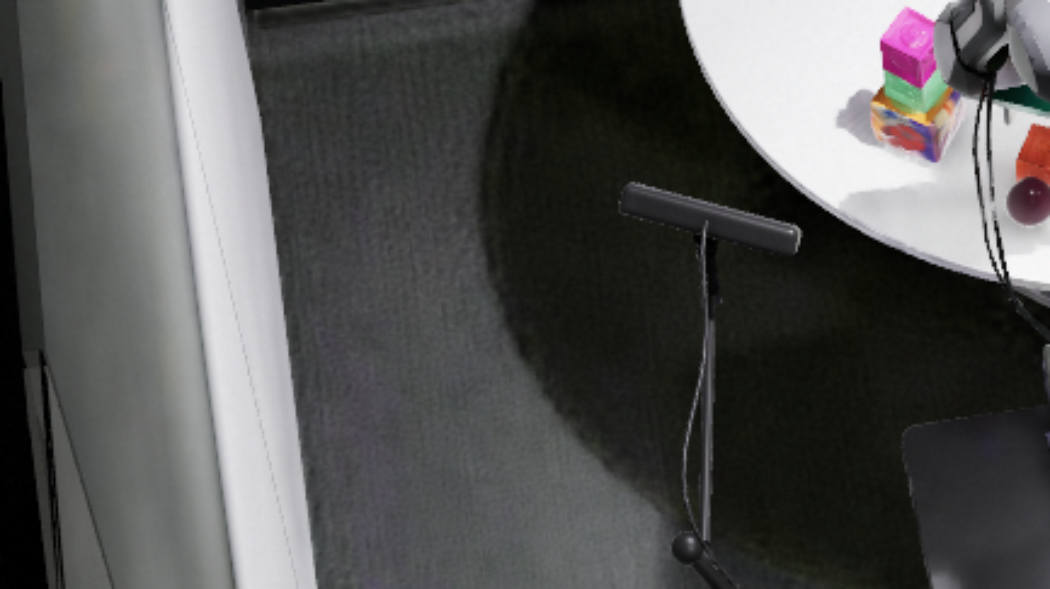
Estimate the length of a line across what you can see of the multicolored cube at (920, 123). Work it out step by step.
True size ≈ 9.5 cm
Endpoints: (870, 119), (957, 126)
Size in pixels = √((957 − 870)² + (126 − 119)²) = 87 px
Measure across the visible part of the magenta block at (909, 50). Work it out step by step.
True size ≈ 7.1 cm
Endpoints: (896, 74), (928, 17)
Size in pixels = √((928 − 896)² + (74 − 17)²) = 65 px
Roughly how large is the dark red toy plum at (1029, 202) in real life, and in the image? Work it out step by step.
True size ≈ 5.5 cm
Endpoints: (1012, 220), (1048, 184)
Size in pixels = √((1048 − 1012)² + (220 − 184)²) = 51 px
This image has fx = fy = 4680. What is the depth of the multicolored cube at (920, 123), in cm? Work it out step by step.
Depth = focal length × true size ÷ size in pixels = 4680 × 9.5 ÷ 87 = 511.0 cm
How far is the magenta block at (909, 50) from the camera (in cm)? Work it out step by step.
Depth = focal length × true size ÷ size in pixels = 4680 × 7.1 ÷ 65 = 511.2 cm
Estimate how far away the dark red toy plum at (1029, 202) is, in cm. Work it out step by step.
Depth = focal length × true size ÷ size in pixels = 4680 × 5.5 ÷ 51 = 504.7 cm
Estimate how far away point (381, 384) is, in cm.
592.4
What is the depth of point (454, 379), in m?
5.922
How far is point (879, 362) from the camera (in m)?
5.902
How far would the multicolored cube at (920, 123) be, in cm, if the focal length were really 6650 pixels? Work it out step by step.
Depth = focal length × true size ÷ size in pixels = 6650 × 9.5 ÷ 87 = 726.1 cm
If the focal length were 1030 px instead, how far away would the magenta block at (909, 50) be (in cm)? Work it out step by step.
Depth = focal length × true size ÷ size in pixels = 1030 × 7.1 ÷ 65 = 112.5 cm
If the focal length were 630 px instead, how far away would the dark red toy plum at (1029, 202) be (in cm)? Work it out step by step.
Depth = focal length × true size ÷ size in pixels = 630 × 5.5 ÷ 51 = 67.9 cm
